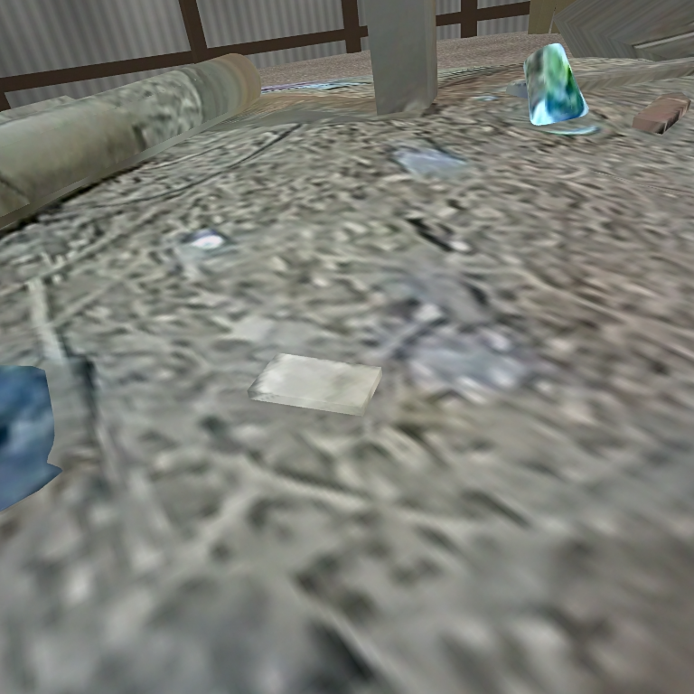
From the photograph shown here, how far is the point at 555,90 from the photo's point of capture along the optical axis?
18.12 inches

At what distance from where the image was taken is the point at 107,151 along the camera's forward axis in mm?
538

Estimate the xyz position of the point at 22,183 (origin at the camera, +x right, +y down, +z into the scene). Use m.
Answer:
(-0.302, -0.152, 0.453)

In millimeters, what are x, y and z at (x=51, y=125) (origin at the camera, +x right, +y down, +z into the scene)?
(-296, -223, 489)

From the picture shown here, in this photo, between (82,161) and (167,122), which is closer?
(82,161)

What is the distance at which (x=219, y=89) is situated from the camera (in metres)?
0.710

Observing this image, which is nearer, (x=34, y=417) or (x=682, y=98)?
(x=34, y=417)

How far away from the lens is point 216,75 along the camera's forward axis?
71.3 cm

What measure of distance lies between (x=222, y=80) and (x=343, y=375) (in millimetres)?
665

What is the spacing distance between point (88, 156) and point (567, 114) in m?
0.488

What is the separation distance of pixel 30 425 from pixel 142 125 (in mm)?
484

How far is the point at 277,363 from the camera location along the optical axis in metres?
0.242

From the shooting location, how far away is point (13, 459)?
0.197 metres

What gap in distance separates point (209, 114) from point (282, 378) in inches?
23.82

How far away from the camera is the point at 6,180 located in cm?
43.9

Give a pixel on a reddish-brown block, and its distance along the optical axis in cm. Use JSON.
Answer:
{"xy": [665, 106], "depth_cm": 48.3}

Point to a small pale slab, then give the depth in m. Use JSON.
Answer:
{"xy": [354, 392], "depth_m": 0.215}

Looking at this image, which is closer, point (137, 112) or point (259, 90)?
point (137, 112)

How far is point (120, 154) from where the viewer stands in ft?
1.834

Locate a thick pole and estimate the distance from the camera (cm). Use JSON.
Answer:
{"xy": [220, 85], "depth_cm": 71.5}
